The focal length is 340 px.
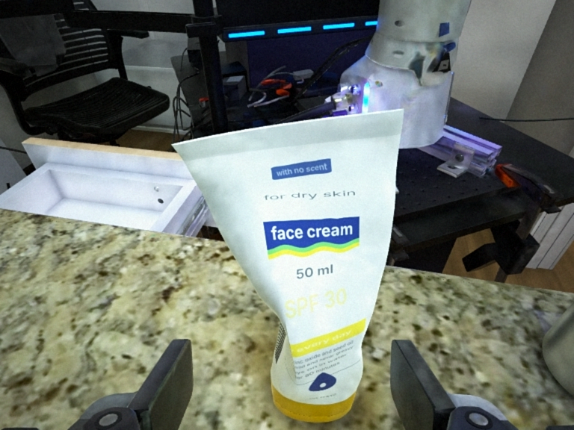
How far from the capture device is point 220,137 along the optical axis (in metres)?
0.090

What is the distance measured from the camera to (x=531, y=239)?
51.0cm

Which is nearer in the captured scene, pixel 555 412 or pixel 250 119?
pixel 555 412

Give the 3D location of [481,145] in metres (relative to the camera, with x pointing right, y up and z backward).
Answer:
(0.304, 0.109, -0.537)

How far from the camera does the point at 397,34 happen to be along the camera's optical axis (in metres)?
0.433

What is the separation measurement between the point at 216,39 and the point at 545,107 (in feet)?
4.294

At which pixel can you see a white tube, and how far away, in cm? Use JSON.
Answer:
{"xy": [296, 189], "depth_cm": 10.1}

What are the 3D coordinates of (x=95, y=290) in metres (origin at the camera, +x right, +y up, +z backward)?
(-0.137, -0.054, -0.245)

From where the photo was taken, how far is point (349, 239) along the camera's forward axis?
0.360ft

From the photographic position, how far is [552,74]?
1269mm

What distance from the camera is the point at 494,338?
21.4cm

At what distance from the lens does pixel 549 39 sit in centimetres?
132.2

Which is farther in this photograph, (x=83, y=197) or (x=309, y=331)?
(x=83, y=197)

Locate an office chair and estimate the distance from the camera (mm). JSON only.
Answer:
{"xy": [110, 118], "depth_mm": 1378}

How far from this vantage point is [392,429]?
175 mm

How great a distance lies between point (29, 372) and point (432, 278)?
26.4 cm

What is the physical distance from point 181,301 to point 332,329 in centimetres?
14.5

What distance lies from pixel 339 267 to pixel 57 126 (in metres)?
1.504

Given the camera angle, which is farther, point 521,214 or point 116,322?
point 521,214
